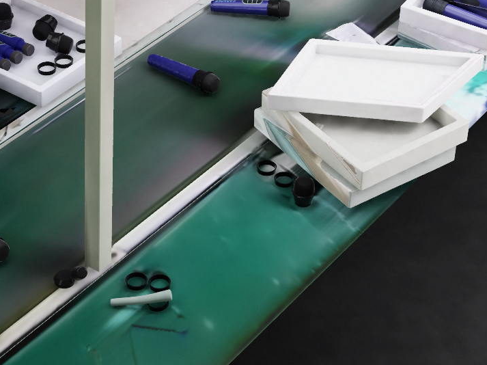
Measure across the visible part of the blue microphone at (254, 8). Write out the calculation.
Physical size ≈ 20.4 cm
Opposite edges: (210, 8), (290, 8)
Size in the image = 290 - 210 = 80 px
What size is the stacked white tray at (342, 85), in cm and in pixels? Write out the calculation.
Physical size ≈ 38.7 cm
Opposite edges: (283, 73), (459, 89)
Size in the image = √((459 - 283)² + (89 - 73)²) = 177 px
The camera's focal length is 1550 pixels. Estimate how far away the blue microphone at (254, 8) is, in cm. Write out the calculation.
Distance = focal length × physical size / size in the image = 1550 × 20.4 / 80 = 395.2 cm
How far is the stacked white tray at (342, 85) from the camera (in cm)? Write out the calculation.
Distance = focal length × physical size / size in the image = 1550 × 38.7 / 177 = 338.9 cm
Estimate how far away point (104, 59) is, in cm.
280.9
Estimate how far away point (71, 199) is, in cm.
327.5
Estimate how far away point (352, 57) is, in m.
3.468
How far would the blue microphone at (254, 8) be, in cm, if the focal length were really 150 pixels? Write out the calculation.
Distance = focal length × physical size / size in the image = 150 × 20.4 / 80 = 38.2 cm
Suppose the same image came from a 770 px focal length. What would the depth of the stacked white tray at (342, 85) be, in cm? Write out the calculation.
Distance = focal length × physical size / size in the image = 770 × 38.7 / 177 = 168.4 cm
